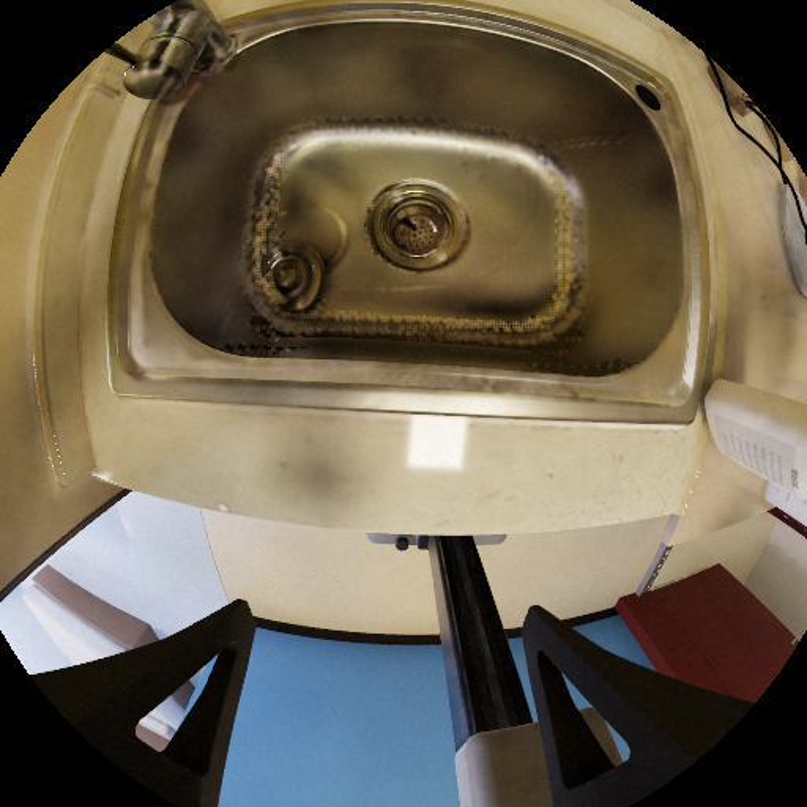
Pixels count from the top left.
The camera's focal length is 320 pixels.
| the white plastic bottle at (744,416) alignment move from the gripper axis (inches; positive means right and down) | 10.2, -1.8 |
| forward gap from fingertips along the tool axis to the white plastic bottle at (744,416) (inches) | 2.7 |
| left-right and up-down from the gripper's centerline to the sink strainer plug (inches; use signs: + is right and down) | -4.7, -6.0 |
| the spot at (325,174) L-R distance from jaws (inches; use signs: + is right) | -3.5 |
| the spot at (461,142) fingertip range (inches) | 17.7 |
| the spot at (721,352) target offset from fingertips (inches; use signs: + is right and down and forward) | 11.2, -3.6, 4.6 |
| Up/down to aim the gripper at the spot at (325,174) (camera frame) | up |
